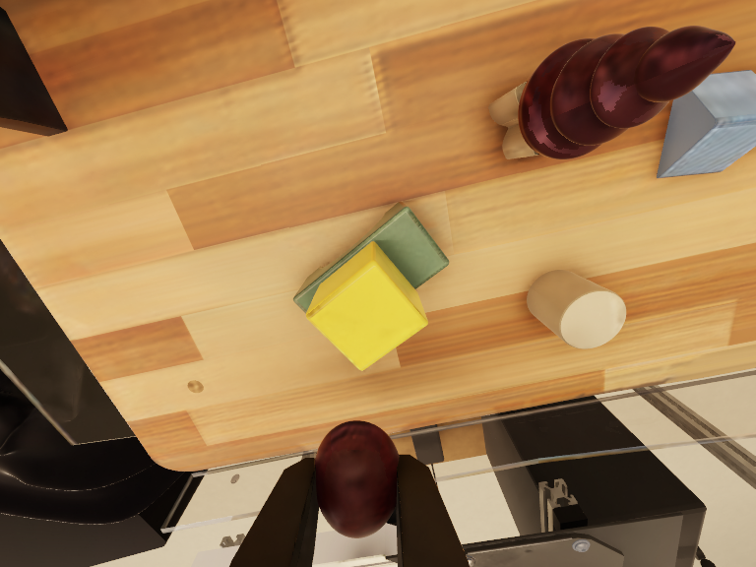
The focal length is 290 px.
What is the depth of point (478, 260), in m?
0.147
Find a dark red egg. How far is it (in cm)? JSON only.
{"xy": [348, 499], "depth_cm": 9.2}
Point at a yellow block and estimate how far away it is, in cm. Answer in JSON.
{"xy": [353, 301], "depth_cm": 9.0}
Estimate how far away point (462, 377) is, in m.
0.171
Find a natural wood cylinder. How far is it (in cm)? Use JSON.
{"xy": [578, 306], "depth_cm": 12.3}
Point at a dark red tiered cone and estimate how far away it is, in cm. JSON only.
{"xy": [588, 93], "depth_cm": 7.7}
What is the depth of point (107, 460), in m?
0.248
